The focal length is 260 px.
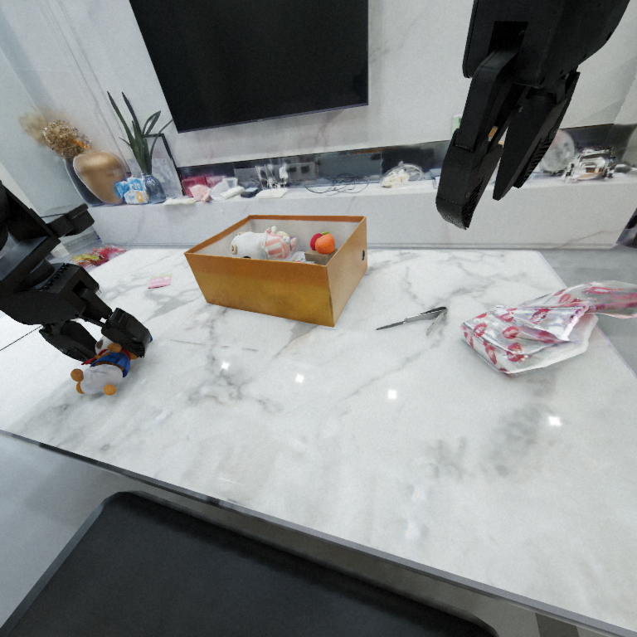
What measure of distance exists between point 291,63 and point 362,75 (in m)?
0.36

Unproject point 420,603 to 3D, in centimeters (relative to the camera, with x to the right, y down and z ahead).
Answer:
(11.2, 31.3, 29.1)

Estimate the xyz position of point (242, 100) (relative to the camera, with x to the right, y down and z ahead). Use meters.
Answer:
(-0.418, -1.199, 1.457)

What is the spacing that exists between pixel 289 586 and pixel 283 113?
1831 millimetres

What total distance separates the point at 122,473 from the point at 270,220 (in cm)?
52.5

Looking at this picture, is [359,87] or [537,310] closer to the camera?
[537,310]

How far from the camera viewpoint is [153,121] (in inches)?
67.49

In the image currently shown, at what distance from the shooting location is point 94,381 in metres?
0.37

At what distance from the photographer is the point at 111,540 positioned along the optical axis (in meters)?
0.36

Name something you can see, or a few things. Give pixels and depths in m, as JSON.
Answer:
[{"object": "crumpled bag", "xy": [557, 315], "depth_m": 0.331}, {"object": "vase", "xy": [149, 187], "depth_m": 1.858}, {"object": "brown plush toy", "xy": [113, 364], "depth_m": 0.389}]

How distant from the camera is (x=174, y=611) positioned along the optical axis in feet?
0.99

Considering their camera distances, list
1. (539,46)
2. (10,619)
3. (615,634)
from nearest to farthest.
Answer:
(539,46) → (615,634) → (10,619)

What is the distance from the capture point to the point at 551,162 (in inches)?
50.87

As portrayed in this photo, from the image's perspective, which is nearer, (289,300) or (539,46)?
(539,46)

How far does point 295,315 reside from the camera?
1.538 feet

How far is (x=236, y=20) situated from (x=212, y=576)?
1.99 metres

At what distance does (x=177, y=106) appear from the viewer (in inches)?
61.63

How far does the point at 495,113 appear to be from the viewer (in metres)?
0.19
